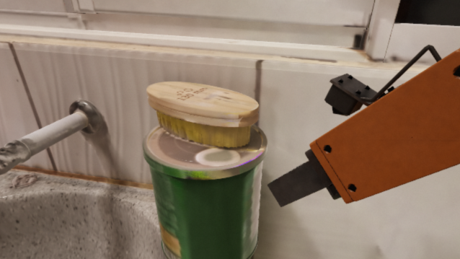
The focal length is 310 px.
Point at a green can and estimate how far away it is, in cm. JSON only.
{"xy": [213, 213], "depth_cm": 30.9}
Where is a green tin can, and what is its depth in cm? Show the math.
Pixel: (218, 162)
Edge pixels: (143, 152), (266, 151)
Size in the image = sqrt((266 - 143)^2 + (152 - 151)^2) = 123 px
Actual size ≈ 12.2 cm
Depth = focal length * actual size / size in the image = 310 * 12.2 / 123 = 30.7 cm
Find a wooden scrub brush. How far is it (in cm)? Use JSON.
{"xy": [178, 107], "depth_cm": 29.8}
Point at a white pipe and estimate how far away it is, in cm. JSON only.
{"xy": [83, 116], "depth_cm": 43.0}
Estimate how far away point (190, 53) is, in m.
0.378
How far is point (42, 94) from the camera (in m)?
0.445
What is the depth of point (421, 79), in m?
0.133
